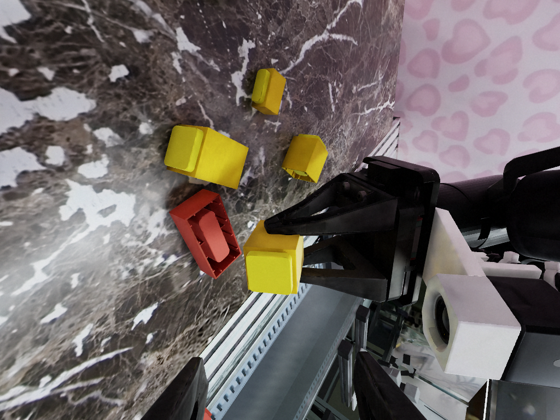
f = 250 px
Prompt: how far away is point <215, 258> from the camera in this shot
(in centimetres) Roughly is fine. Number only.
Response: 20

Prompt: In three-dimensional space, how far apart are the long red toy brick at <196, 227> and the yellow toy brick at <263, 263> (centimetres)? Roughly is fine. Number only.
Response: 7

Prompt: Which has the larger depth value, point <299, 16> or point <549, 204>?
Response: point <299, 16>

Prompt: Going by depth from the camera, is the long red toy brick at <196, 227> the nearer one relative to the yellow toy brick at <263, 263>? (Y/N)
Response: N.

Prompt: Of point <134, 142> and point <398, 110>, is the latter farther from the camera? (Y/N)
Response: Y.

